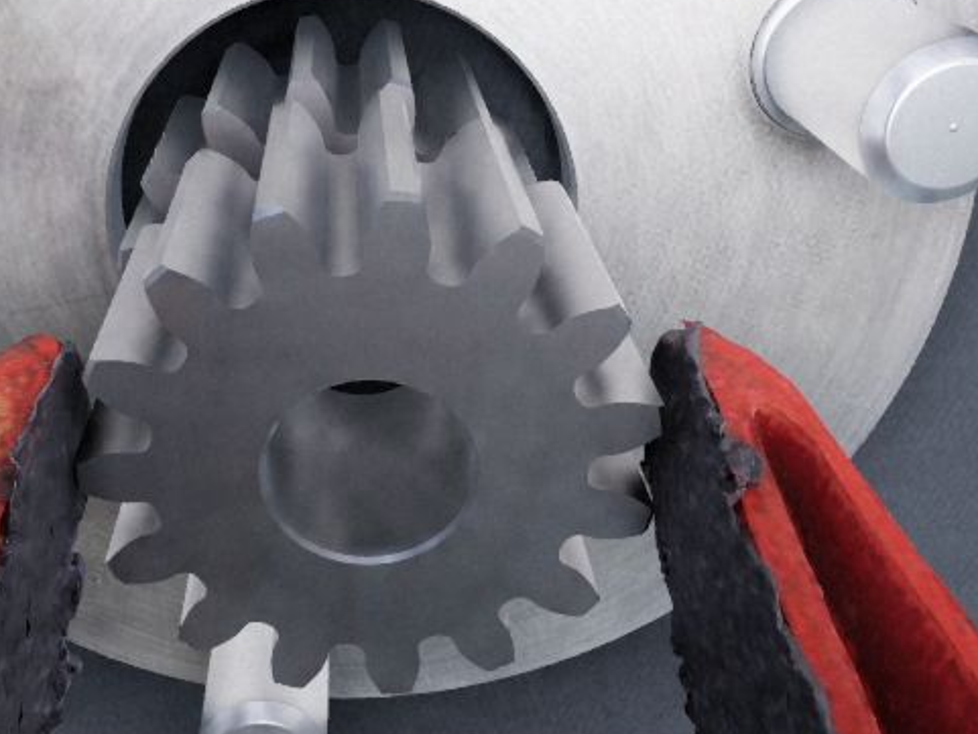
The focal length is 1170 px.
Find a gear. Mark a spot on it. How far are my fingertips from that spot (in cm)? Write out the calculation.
Where the fingertips would meet: at (363, 396), depth ≈ 9.5 cm
Gear: at (318, 234), depth ≈ 7.8 cm
Forward = object depth − fingertip depth = 7.8 − 9.5 = -1.7 cm
Right of the fingertips ≈ -0.3 cm
Down from the fingertips ≈ -1.2 cm
Distance = √(forward² + right² + down²) = √((-1.7)² + (-0.3)² + (-1.2)²) = 2.1 cm
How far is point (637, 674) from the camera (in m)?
0.17
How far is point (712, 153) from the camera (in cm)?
12.4
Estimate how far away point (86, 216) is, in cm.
12.7
